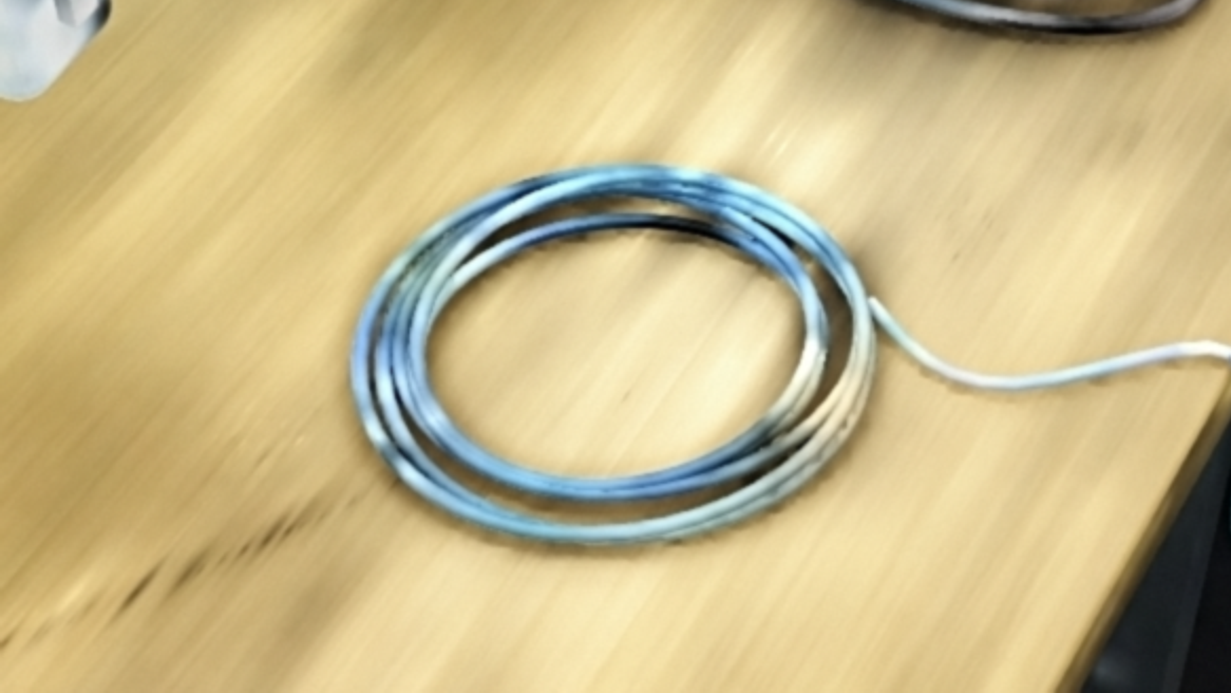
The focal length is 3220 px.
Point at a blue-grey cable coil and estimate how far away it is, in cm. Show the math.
Pixel: (832, 423)
Endpoints: (350, 354), (876, 354)
Size in the image = 876 − 350 = 526 px
Physical size ≈ 16.1 cm
Distance from the camera = focal length × physical size / size in the image = 3220 × 16.1 / 526 = 98.6 cm
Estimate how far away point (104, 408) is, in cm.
97.9
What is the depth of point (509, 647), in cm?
92.7
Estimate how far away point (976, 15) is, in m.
1.103
